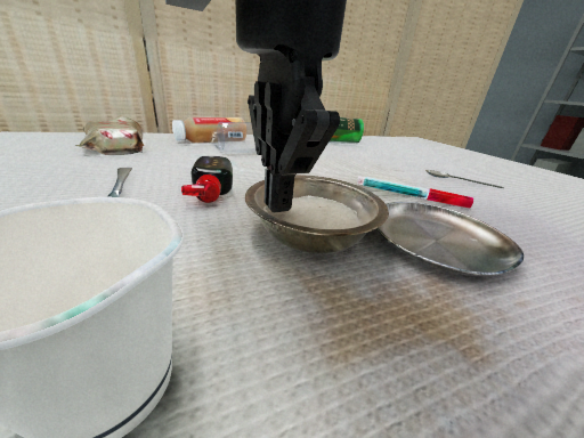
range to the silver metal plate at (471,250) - 25.3cm
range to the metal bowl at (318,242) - 20.2cm
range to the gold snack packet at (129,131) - 43.3cm
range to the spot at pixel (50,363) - 6.3cm
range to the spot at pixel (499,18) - 103.2cm
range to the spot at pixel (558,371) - 14.4cm
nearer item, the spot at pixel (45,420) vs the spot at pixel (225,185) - the spot at pixel (45,420)
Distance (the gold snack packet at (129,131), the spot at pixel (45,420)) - 46.4cm
